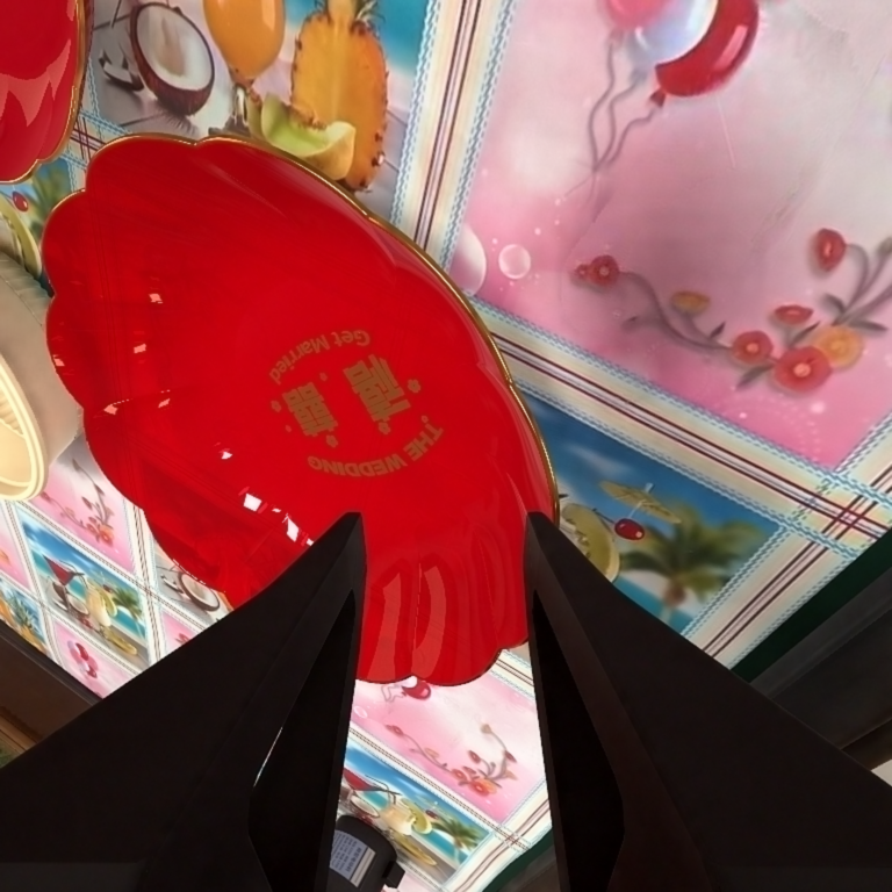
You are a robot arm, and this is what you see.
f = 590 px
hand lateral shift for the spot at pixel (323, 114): Left: 0.037 metres
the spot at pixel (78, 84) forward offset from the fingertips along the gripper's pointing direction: 0.126 metres
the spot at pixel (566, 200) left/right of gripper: Right
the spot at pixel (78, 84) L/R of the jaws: Left
